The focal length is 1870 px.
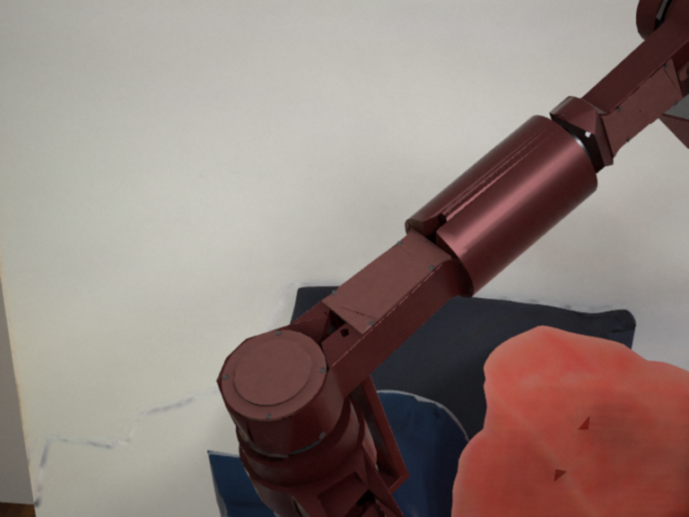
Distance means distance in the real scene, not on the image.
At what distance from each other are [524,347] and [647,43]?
19.35 inches

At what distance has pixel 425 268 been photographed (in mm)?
1077

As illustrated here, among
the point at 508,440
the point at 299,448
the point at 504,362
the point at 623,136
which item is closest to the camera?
the point at 299,448

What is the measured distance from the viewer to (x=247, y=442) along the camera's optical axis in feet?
3.525

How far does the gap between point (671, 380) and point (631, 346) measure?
170 millimetres

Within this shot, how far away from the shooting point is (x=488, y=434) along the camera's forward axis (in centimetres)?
145.6

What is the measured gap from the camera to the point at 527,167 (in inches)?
43.06

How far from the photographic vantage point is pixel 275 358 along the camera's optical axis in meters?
1.059

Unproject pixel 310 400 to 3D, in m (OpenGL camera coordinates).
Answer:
(-0.019, -0.079, -1.039)

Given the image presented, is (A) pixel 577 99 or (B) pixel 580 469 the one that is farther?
(B) pixel 580 469

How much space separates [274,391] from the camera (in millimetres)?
1045

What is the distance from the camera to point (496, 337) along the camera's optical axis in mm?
1717

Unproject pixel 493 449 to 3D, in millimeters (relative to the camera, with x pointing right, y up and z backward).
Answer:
(116, -148, -1443)

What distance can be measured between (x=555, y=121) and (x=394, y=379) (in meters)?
0.621

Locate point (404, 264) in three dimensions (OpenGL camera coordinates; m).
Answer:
(0.035, -0.003, -1.083)

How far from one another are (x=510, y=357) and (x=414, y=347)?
16.9 cm

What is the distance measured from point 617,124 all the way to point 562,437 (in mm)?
391

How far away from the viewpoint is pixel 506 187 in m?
1.089

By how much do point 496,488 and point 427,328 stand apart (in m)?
0.324

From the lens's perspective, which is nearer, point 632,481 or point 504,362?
point 632,481

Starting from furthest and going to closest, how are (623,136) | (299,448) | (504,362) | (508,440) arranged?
(504,362)
(508,440)
(623,136)
(299,448)

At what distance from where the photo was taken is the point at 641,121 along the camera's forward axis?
114.1cm

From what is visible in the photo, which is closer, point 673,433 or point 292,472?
point 292,472
